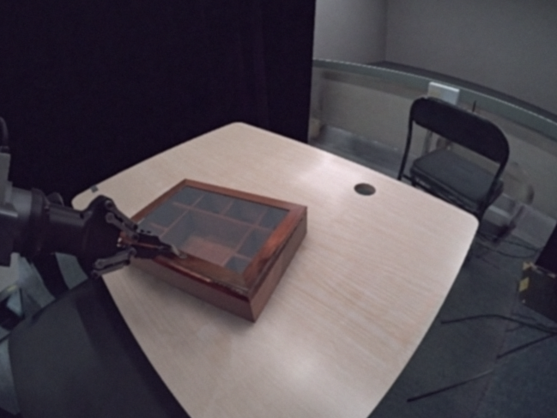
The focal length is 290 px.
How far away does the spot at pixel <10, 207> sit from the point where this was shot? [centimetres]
14.4 cm.
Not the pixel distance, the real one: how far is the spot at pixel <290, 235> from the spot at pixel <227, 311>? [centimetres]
14.3 cm.
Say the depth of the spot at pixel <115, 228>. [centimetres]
27.9 cm.
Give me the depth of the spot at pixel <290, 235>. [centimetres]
42.0 cm.
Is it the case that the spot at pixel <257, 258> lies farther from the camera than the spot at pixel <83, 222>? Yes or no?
Yes.
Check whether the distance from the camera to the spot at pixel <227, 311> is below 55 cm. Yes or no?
Yes.
